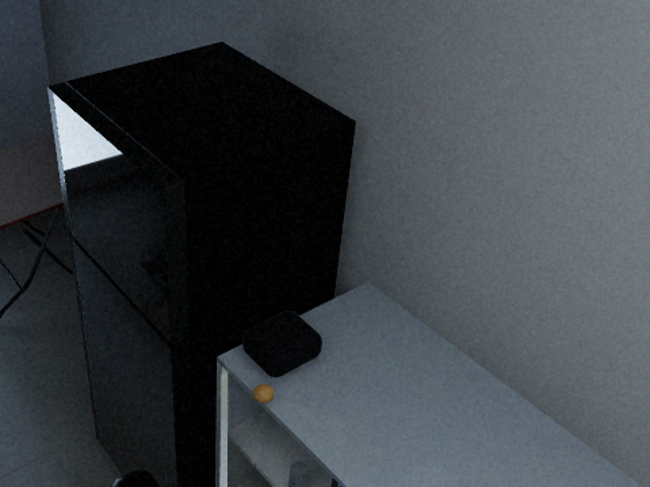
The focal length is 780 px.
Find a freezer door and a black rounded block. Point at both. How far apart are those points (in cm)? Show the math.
Freezer door: at (113, 196), depth ≈ 214.3 cm
Black rounded block: at (278, 345), depth ≈ 212.6 cm
Gap in the image plane ≈ 60.9 cm
Depth gap = 214.3 − 212.6 = 1.7 cm
Distance = √(gap in the image plane² + depth gap²) = √(60.9² + 1.7²) = 60.9 cm
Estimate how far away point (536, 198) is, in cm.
187.1
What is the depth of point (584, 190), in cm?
175.7
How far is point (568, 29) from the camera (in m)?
1.653
